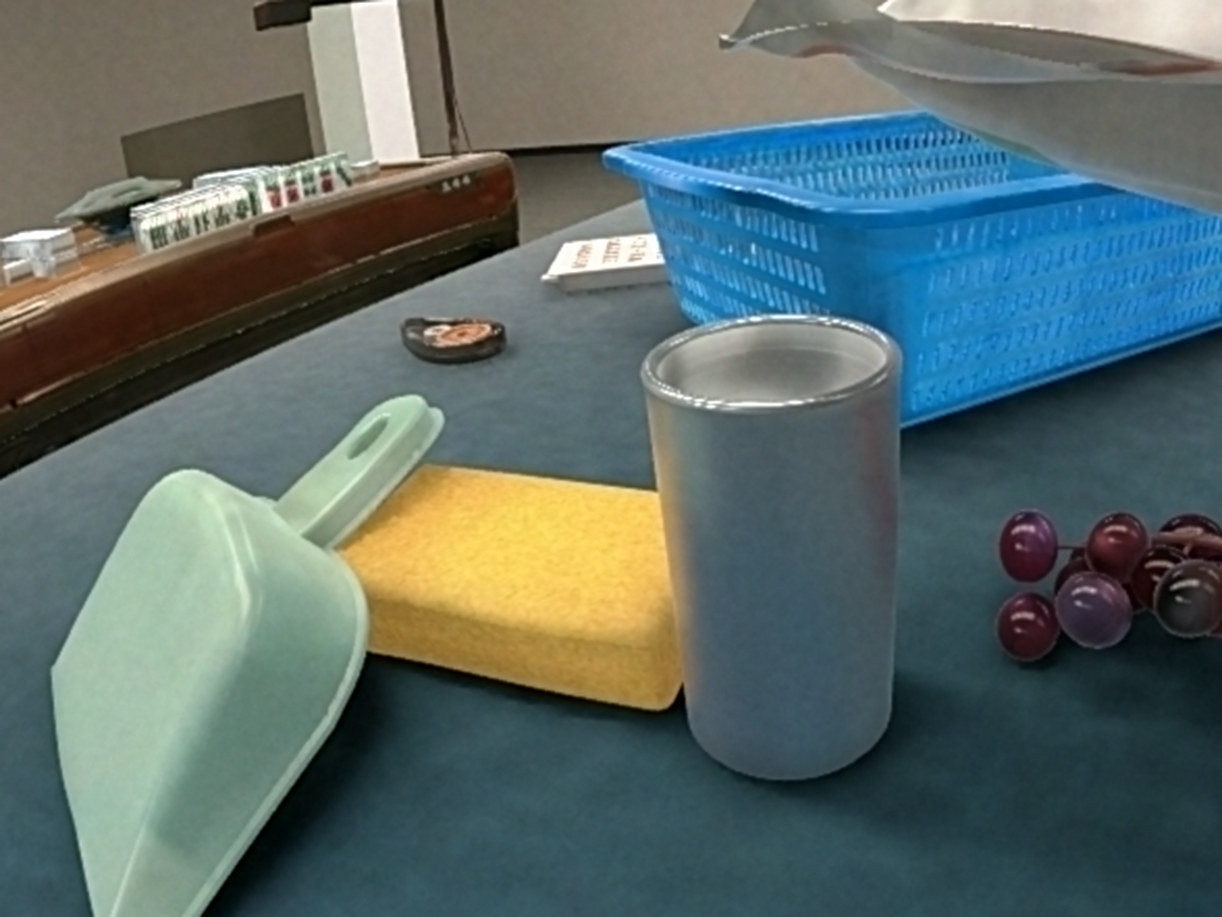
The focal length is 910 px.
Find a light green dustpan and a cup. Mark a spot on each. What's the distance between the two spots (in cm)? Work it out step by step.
Light green dustpan: pixel (208, 643), depth ≈ 19.1 cm
Cup: pixel (819, 452), depth ≈ 16.7 cm
Difference in the image plane ≈ 14.7 cm
Depth difference = 19.1 - 16.7 = 2.4 cm
Distance = √(difference in the image plane² + depth difference²) = √(14.7² + 2.4²) = 14.9 cm
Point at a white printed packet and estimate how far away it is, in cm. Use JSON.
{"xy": [628, 260], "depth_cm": 61.8}
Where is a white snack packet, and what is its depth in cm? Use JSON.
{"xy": [1183, 44], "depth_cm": 6.0}
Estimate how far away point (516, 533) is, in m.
0.265
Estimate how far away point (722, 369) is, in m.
0.210
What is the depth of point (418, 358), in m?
0.516
